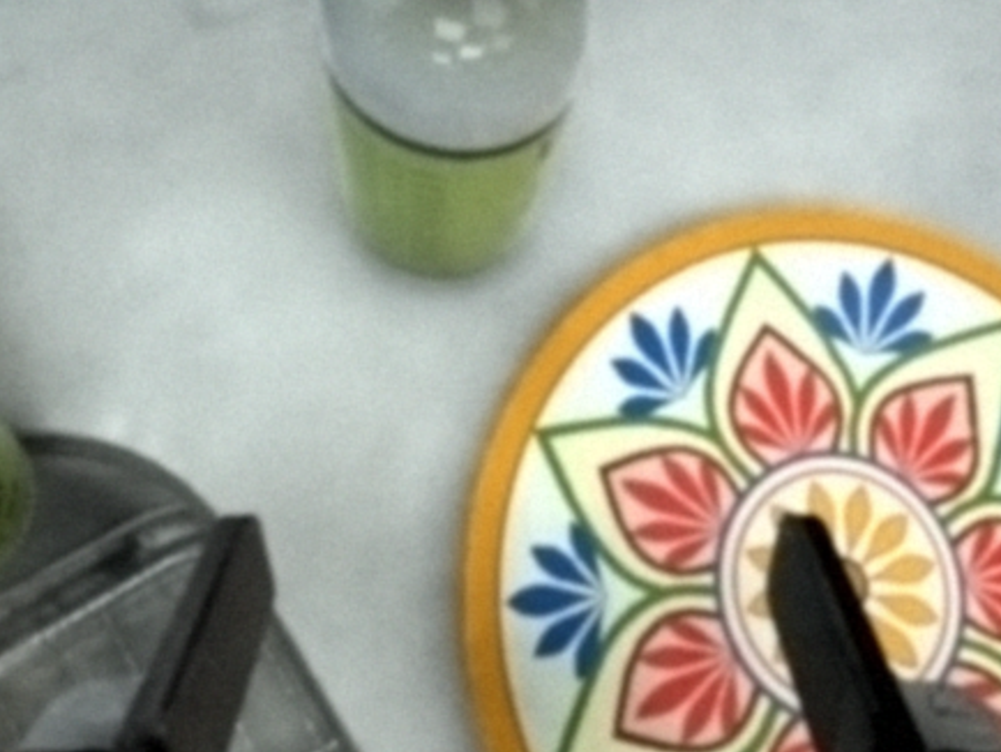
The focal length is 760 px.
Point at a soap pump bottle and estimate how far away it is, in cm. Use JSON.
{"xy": [407, 58], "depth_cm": 16.6}
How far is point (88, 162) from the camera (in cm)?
26.8
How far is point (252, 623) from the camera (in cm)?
12.4
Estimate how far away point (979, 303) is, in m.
0.292
